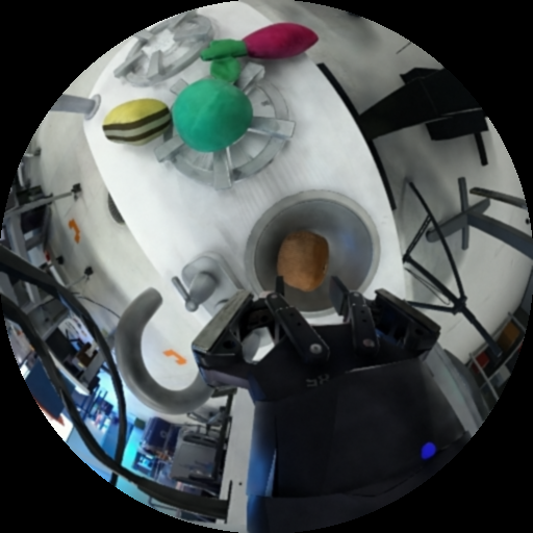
sideways and up-down gripper shift to the brown rounded block near (308, 260)	0.3 inches to the right, 0.6 inches up
the point at (374, 286) ahead of fingertips along the tool axis	1.8 inches
lateral gap from the gripper to the point at (308, 315)	0.7 inches to the right
side offset from the fingertips to the point at (351, 156)	2.0 inches to the right
